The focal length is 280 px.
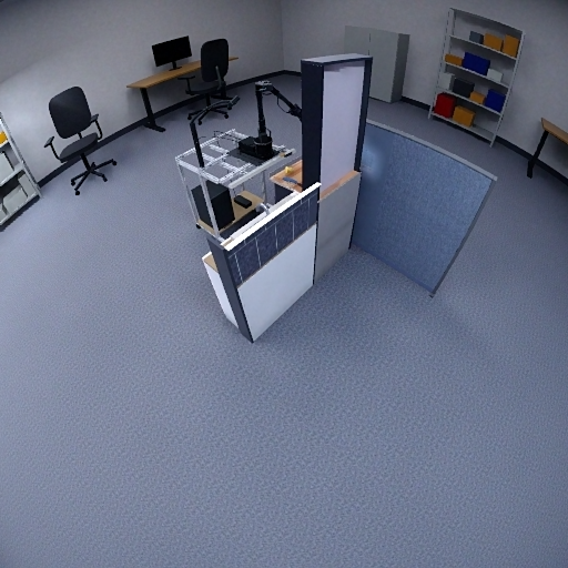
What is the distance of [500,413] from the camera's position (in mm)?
1087

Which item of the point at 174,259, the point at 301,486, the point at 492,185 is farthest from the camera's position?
the point at 174,259

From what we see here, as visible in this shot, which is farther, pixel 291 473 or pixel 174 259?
pixel 174 259

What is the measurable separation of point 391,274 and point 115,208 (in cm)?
235.9

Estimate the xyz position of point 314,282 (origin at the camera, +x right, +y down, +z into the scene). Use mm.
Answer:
(176, -10, 1629)

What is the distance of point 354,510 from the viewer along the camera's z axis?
0.920 meters

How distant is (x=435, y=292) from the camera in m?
1.540

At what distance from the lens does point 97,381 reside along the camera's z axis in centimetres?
129.7

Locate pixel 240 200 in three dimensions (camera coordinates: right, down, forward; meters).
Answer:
(-0.311, -0.594, 1.938)

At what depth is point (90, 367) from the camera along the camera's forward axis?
134.3 cm

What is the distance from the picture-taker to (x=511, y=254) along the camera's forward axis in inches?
67.88

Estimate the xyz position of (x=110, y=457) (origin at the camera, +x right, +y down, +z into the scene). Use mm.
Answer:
(-873, 873, 1052)

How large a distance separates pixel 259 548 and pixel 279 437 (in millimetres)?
543

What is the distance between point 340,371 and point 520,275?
5.241ft

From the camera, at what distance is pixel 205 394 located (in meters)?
1.272

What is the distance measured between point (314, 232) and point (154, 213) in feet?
4.927

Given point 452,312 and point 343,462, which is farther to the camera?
point 452,312

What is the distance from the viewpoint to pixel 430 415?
1.146m

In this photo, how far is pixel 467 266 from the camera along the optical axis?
1668mm

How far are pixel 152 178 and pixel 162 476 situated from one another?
253.4 cm

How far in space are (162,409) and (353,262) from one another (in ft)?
4.502

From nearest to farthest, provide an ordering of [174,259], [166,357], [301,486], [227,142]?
[301,486] → [166,357] → [174,259] → [227,142]
